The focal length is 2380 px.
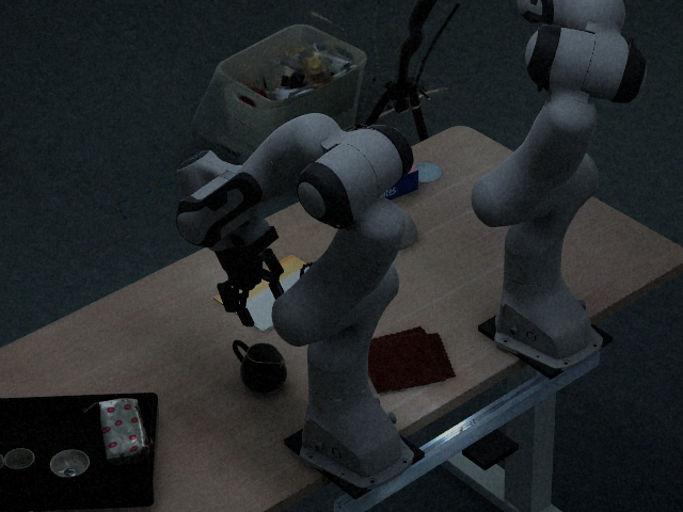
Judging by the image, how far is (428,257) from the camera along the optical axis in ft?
16.074

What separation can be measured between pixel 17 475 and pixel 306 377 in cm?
60.8

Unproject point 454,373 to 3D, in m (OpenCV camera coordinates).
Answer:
(0.218, 0.228, 4.601)

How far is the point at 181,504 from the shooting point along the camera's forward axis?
4.330m

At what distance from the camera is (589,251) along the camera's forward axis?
16.095ft

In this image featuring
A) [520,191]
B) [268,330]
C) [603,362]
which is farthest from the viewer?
[603,362]

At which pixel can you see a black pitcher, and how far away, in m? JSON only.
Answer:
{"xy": [266, 372], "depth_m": 4.537}

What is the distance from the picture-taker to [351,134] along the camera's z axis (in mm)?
4020

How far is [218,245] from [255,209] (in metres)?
0.128

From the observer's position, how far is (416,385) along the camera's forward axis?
4.573m

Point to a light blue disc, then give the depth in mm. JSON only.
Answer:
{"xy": [429, 173], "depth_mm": 5133}

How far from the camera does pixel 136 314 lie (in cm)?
477.1

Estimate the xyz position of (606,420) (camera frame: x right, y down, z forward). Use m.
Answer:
(0.655, 0.407, 5.867)

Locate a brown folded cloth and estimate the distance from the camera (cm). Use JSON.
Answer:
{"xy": [397, 352], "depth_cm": 464.9}

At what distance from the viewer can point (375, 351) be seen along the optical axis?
4.653 metres

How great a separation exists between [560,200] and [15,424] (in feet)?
3.658

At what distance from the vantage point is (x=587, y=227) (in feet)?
16.305

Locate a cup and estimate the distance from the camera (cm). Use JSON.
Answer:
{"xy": [22, 465], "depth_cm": 440.3}

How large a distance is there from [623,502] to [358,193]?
1.929 metres

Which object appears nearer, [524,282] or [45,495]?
[45,495]

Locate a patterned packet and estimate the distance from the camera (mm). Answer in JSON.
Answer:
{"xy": [118, 443], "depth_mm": 4394}

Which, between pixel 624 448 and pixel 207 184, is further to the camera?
pixel 624 448
